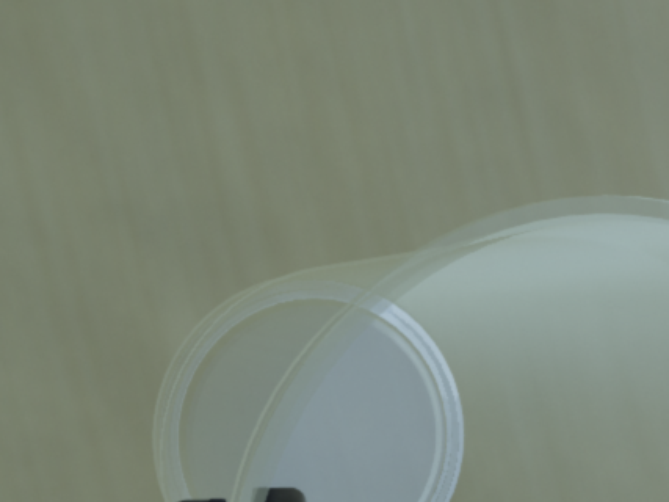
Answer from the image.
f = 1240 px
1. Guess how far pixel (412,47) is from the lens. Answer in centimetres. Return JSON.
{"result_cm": 28.7}
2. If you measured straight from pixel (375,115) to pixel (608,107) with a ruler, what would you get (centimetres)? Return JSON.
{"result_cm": 5.9}
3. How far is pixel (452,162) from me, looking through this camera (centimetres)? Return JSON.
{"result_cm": 29.1}
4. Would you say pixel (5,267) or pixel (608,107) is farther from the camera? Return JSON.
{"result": "pixel (608,107)"}
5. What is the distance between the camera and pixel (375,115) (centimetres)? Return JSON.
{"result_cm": 28.5}
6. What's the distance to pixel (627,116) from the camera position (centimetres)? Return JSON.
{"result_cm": 30.4}
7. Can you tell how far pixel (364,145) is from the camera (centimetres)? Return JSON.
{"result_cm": 28.5}
